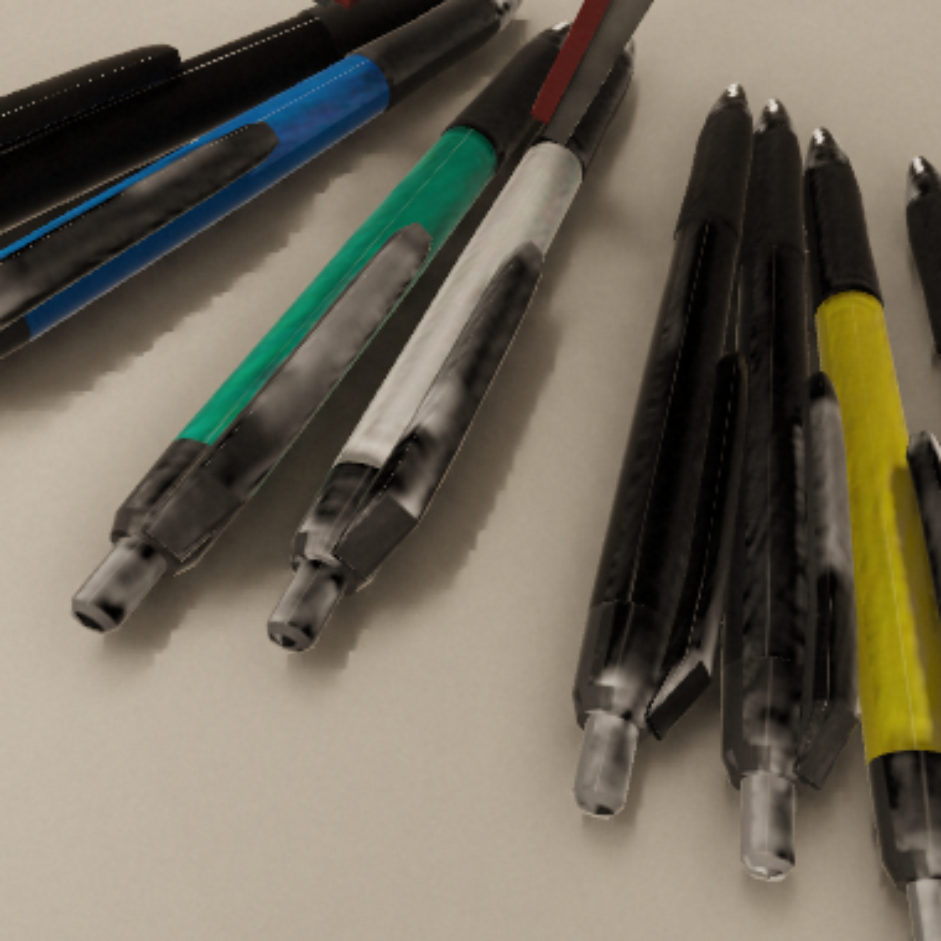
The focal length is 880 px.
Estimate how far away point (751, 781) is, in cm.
8.4
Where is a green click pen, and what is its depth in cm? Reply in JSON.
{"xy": [194, 474], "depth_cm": 8.3}
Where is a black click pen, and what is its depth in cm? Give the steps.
Position in the image: (692, 390)
Opposite edges: (626, 443), (742, 465)
Apparent size = √((742 − 626)² + (465 − 443)²) = 118 px
Real size ≈ 1.4 cm
Depth = focal length × real size / apparent size = 880 × 1.4 / 118 = 10.4 cm
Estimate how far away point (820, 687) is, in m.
0.085
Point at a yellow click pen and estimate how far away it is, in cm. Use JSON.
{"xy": [917, 635], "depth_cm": 9.5}
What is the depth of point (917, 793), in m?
0.085
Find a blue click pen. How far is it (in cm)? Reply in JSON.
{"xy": [16, 288], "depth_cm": 9.3}
